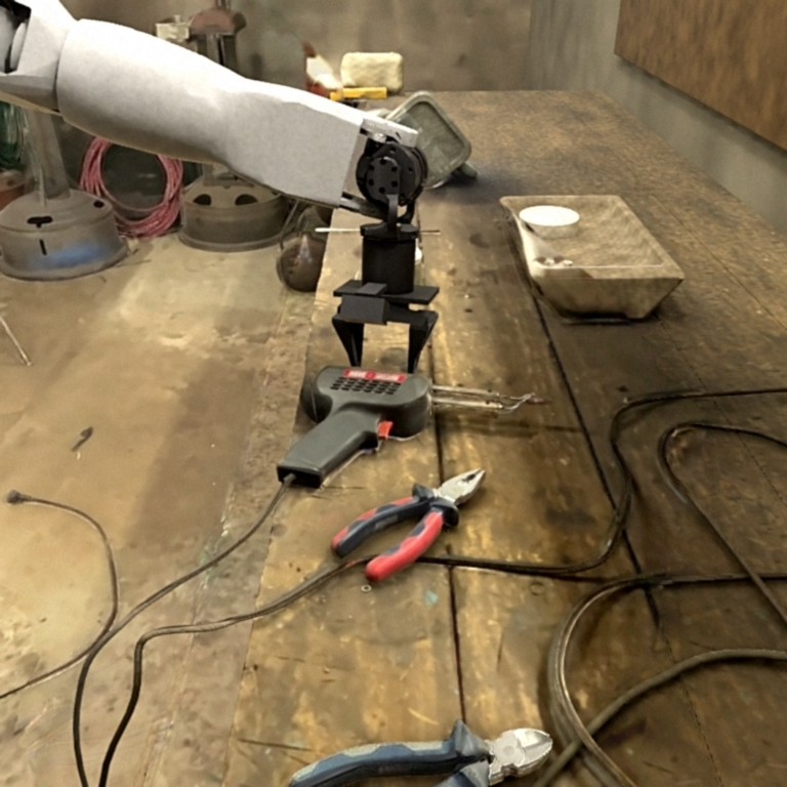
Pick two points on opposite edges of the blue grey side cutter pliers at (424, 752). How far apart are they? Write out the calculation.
Physical size ≈ 12.8 cm
Edges: (338, 752), (550, 752)
Apparent size = 550 - 338 = 212 px
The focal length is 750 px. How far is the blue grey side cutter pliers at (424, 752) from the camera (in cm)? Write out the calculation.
Distance = focal length · physical size / apparent size = 750 · 12.8 / 212 = 45.3 cm
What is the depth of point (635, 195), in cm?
143.2
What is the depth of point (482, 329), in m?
0.963
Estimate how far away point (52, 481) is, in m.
2.110
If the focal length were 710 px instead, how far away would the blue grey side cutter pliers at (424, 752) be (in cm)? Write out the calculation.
Distance = focal length · physical size / apparent size = 710 · 12.8 / 212 = 42.9 cm
